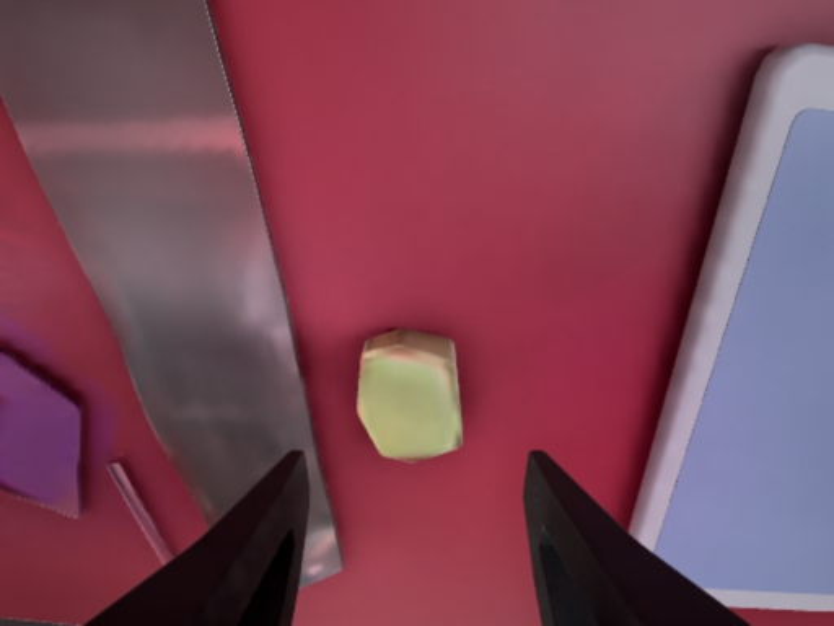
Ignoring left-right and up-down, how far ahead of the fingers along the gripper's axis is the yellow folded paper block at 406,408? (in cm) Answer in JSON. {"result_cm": 2.3}
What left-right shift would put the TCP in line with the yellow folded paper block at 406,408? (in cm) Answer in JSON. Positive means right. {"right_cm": -0.3}
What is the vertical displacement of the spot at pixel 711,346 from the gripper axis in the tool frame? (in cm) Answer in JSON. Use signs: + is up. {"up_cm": 1.6}
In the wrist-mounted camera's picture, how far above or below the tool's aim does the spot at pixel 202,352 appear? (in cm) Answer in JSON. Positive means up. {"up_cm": 1.0}
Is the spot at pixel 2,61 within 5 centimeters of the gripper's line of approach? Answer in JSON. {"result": false}
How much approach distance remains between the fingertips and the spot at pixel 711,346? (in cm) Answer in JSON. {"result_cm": 2.4}
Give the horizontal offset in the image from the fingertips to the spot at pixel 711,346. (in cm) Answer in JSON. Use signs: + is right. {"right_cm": 7.0}
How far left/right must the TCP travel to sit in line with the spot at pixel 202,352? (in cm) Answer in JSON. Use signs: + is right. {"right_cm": -5.4}
